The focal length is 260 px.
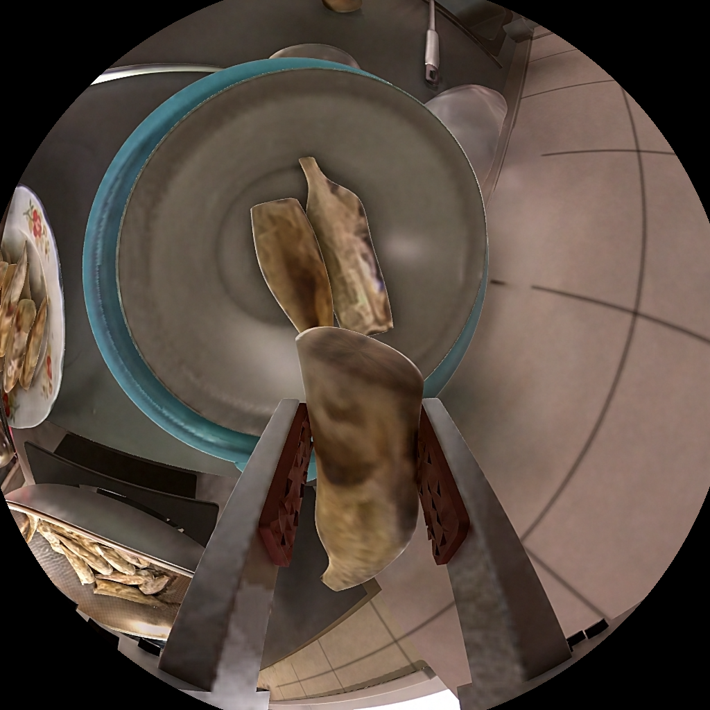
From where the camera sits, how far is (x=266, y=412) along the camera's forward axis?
0.13 meters

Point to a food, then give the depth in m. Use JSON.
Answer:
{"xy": [354, 469], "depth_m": 0.060}

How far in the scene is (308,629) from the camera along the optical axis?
0.660 feet

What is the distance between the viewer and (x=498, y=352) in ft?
0.57

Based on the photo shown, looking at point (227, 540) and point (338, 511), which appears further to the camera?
point (338, 511)

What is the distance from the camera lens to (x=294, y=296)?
5.02 inches

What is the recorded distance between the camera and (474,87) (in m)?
0.15

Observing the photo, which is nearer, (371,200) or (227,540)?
(227,540)

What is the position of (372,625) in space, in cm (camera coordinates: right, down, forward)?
(1.8, 26.9, 15.9)

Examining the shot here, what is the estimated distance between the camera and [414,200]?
5.39 inches

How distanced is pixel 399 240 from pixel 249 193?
0.10 m

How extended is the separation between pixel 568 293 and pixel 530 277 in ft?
0.12

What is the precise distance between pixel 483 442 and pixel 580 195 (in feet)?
0.71

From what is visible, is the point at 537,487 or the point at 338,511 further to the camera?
the point at 537,487

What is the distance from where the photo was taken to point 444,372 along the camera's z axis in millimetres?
159

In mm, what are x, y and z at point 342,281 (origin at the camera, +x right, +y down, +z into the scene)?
(-7, -42, 146)

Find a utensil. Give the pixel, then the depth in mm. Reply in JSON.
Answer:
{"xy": [426, 74], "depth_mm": 157}

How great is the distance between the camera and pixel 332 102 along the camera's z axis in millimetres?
79

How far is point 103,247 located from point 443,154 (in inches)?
6.49
